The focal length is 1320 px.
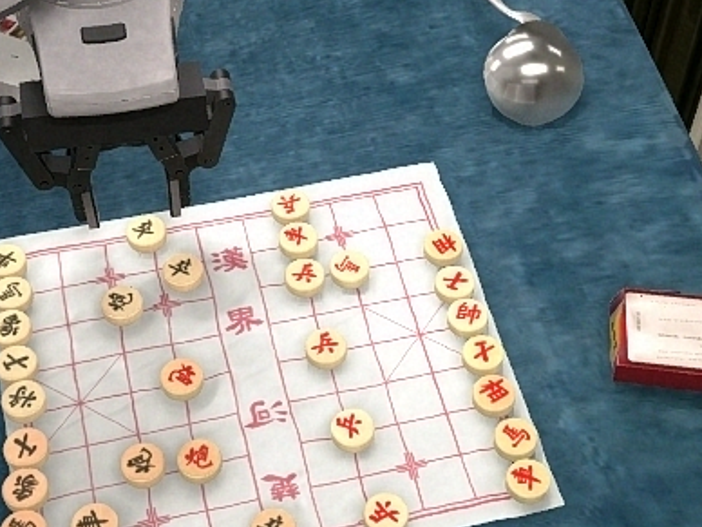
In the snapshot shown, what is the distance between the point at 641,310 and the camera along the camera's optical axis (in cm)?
80.2

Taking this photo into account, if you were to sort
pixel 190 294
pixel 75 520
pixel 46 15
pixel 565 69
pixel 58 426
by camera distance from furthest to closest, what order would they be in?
pixel 565 69 > pixel 190 294 > pixel 58 426 > pixel 75 520 > pixel 46 15

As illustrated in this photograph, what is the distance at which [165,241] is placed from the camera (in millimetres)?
851

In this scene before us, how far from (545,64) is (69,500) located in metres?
0.431

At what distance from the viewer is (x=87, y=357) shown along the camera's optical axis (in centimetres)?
79.8

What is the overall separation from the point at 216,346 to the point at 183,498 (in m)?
0.104

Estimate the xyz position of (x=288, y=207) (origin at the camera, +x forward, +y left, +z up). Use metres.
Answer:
(0.860, 0.041, 0.037)

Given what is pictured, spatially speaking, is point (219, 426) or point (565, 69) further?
point (565, 69)

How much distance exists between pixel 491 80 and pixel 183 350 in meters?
0.291

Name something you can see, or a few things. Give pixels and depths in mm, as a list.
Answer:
- silver ladle (545, 84): 907 mm

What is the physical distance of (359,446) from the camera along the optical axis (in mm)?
755

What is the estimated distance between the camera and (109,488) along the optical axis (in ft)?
2.446

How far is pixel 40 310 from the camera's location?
819mm

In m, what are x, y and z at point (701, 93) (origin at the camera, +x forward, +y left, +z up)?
(1.030, -0.276, 0.134)

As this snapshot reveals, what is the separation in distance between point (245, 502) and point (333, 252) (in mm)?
185

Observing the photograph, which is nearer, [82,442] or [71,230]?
[82,442]

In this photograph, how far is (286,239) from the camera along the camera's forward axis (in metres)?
0.844

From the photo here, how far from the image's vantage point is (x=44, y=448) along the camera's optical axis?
0.750m
